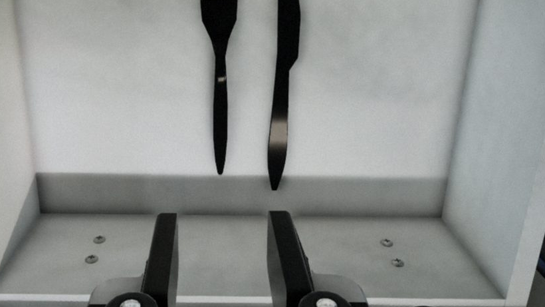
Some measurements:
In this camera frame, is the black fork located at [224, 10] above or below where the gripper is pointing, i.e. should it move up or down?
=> up
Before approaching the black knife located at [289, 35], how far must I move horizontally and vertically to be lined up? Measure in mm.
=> 44 mm right, 29 mm up
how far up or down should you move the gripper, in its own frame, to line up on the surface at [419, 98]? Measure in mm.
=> 15 mm down
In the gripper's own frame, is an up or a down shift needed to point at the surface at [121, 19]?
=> up
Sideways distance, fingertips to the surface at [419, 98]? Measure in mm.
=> 135 mm right
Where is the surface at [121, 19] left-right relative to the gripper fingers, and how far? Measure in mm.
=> 64 mm left
